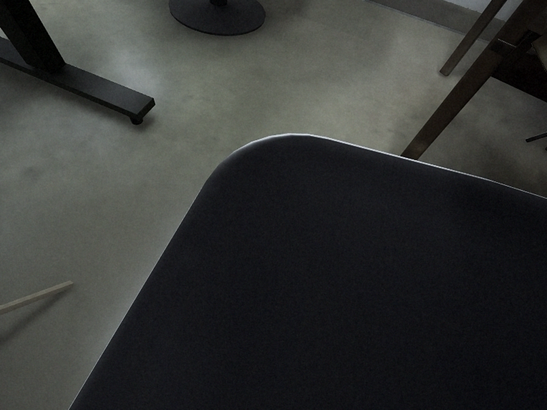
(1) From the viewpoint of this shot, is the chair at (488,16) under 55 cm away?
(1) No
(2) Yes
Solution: 1
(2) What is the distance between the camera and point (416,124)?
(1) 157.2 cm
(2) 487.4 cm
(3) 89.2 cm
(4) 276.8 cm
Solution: 3
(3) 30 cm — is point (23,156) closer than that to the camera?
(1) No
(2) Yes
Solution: 1
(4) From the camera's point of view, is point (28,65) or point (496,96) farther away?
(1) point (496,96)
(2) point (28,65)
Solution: 1
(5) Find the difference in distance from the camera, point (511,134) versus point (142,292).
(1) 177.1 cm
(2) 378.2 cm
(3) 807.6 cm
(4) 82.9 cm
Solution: 4
